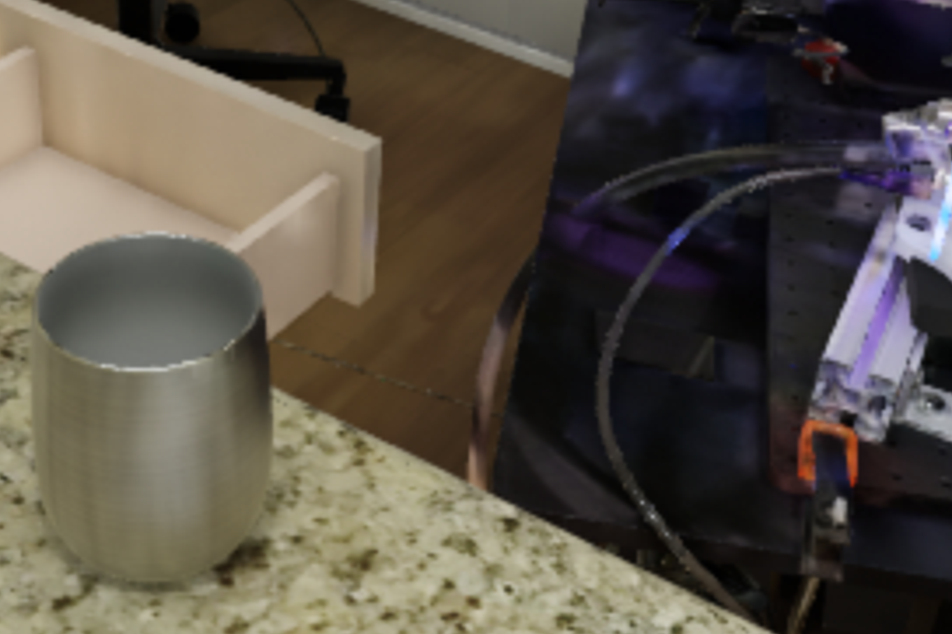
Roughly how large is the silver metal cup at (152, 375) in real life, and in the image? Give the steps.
Actual span ≈ 12.6 cm
Opposite edges: (152, 232), (152, 581)
Span in the image = 581 − 232 = 349 px
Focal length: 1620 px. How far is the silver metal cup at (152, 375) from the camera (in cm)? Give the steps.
Distance = focal length × actual span / span in the image = 1620 × 12.6 / 349 = 58.5 cm
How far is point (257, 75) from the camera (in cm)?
239.0
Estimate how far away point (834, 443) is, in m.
0.830
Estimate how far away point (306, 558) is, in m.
0.613
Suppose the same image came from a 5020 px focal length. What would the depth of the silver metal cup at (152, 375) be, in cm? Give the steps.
Distance = focal length × actual span / span in the image = 5020 × 12.6 / 349 = 181.2 cm
